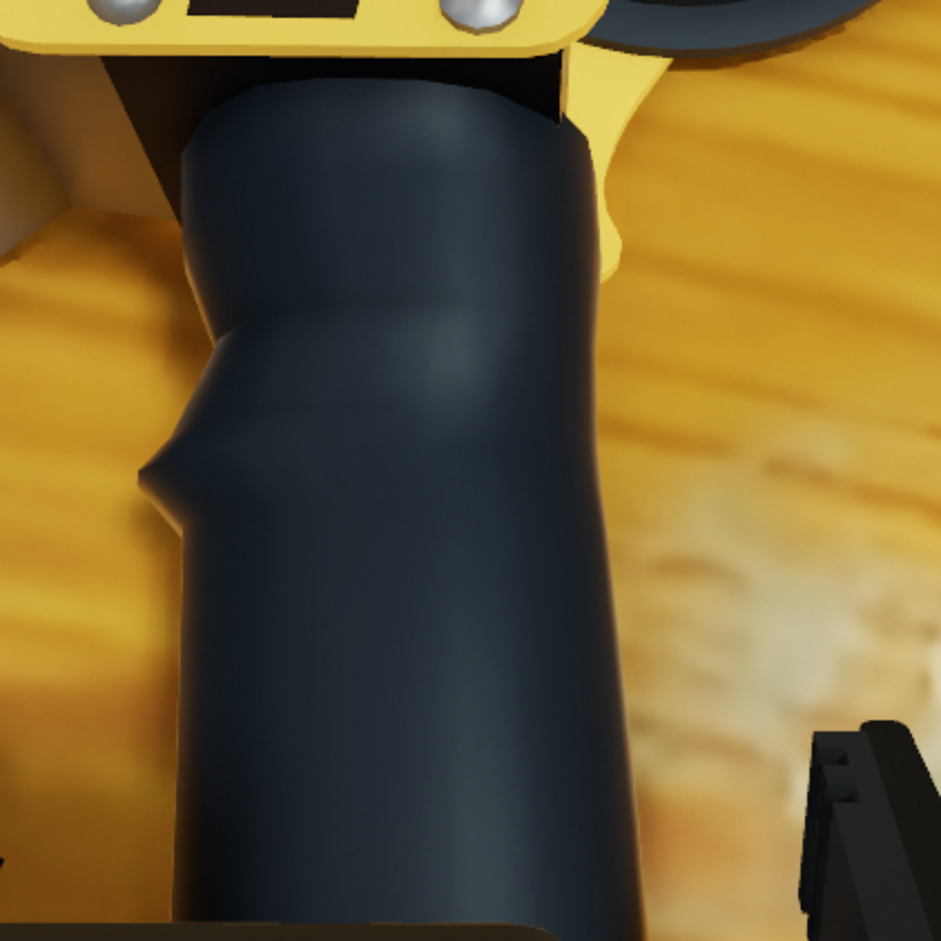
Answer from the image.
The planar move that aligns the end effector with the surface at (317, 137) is 1 centimeter left and 4 centimeters up.
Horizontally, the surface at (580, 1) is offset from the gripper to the right.
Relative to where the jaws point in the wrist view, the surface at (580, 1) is 5 centimeters up.
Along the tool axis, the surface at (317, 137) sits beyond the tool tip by 4 centimeters.
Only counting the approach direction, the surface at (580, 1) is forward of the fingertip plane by 4 centimeters.
